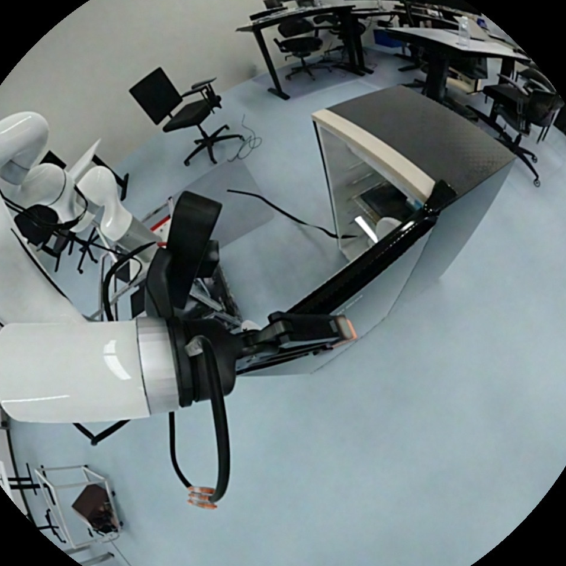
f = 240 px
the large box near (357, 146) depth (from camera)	475 mm.
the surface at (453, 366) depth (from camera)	892 mm.
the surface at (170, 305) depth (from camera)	182 mm.
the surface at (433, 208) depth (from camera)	343 mm.
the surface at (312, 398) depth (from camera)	1043 mm.
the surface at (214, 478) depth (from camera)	977 mm.
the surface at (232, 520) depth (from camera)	839 mm.
